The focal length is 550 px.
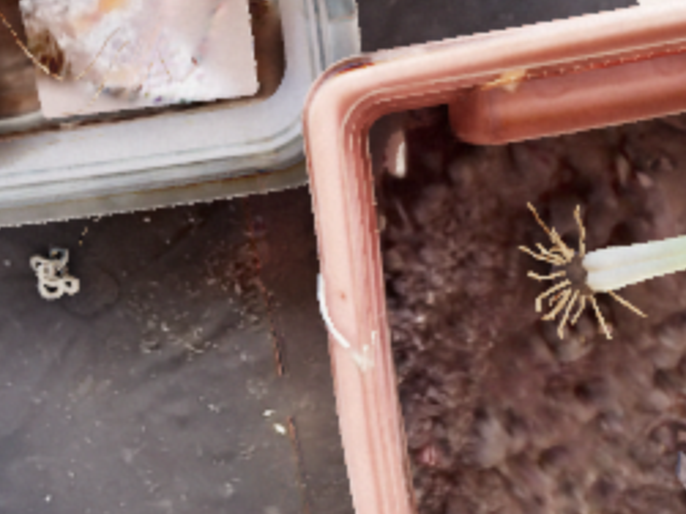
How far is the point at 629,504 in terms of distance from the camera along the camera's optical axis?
0.312 m

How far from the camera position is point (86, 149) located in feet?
0.861

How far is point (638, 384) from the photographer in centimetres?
29.0

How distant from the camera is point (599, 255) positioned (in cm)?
22.4

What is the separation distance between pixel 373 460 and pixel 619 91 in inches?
6.05

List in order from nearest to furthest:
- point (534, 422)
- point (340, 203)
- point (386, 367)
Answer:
point (340, 203) < point (386, 367) < point (534, 422)

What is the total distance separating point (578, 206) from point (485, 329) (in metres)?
0.067

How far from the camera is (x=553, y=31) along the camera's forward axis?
0.528 feet

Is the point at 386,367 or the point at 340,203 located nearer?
the point at 340,203

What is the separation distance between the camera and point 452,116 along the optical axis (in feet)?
0.751

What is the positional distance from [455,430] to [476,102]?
0.163 meters

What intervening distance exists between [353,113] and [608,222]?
13.9cm

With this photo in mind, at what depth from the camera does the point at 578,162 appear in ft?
0.815

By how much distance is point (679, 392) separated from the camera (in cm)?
29.4

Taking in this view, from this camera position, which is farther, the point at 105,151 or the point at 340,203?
the point at 105,151

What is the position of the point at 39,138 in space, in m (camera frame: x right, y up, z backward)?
(-0.178, 0.070, -0.287)

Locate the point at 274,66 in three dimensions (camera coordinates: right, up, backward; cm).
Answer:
(-4.0, 10.7, -29.0)
